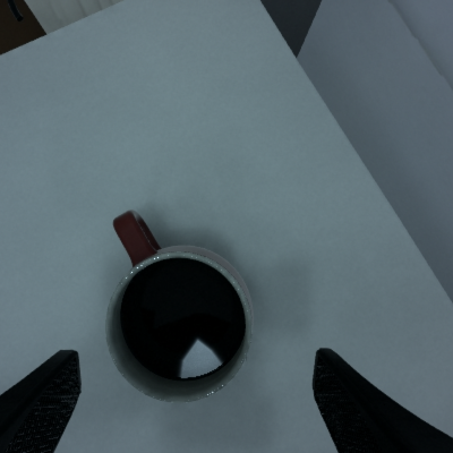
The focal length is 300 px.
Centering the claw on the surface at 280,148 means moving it 3 inches to the right and 3 inches up.
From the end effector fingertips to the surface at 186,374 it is 3 inches.
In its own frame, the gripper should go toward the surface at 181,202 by 1 inch to the left and 2 inches up.
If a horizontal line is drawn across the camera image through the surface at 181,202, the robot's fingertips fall below it.
